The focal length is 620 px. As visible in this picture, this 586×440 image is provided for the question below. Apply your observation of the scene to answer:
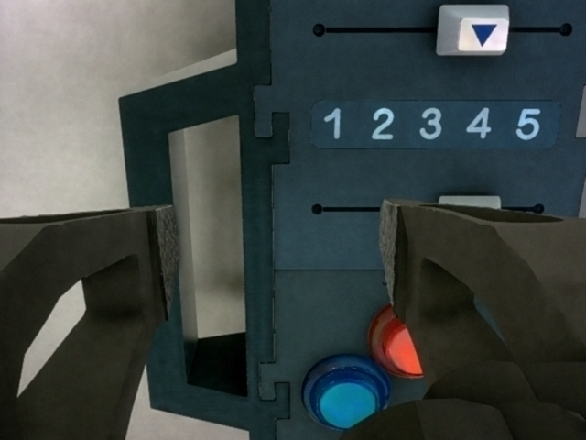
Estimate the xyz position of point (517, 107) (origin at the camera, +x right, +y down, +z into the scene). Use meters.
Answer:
(0.069, -0.034, 0.190)

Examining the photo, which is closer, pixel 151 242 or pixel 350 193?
pixel 151 242

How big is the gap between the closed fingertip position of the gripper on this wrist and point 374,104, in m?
0.073

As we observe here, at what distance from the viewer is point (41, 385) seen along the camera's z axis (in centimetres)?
10.5

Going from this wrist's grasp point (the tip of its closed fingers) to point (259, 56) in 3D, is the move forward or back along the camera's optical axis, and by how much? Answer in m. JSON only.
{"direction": "forward", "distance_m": 0.049}

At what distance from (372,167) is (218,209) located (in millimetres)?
115

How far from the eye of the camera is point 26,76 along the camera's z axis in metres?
0.271

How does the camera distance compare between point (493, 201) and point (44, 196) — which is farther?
point (44, 196)

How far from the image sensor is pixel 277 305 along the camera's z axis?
21.6 centimetres

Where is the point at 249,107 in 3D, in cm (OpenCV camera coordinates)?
(-1.3, -3.4, 19.0)

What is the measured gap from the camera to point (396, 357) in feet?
0.697

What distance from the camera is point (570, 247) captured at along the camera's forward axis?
71 millimetres

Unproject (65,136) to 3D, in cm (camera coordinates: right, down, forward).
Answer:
(-10.3, -3.8, 28.1)

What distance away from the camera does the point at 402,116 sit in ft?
0.627

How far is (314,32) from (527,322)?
134 mm

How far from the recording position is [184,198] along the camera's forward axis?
0.224 metres

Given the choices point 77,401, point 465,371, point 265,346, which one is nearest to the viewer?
point 465,371

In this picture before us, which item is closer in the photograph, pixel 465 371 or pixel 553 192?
pixel 465 371

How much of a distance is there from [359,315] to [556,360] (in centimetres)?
15.5

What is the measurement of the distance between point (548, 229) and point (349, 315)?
5.76 inches

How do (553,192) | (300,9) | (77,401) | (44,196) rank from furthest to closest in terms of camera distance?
(44,196)
(553,192)
(300,9)
(77,401)

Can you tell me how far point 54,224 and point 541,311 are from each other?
61 millimetres

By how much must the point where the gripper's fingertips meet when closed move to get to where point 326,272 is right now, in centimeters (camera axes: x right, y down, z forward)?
(1.5, 1.3, 7.5)

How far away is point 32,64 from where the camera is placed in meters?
0.269

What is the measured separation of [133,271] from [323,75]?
0.318ft

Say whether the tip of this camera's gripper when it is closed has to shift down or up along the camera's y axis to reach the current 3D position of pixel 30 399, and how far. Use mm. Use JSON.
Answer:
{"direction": "down", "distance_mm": 25}

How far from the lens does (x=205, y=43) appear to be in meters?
0.266
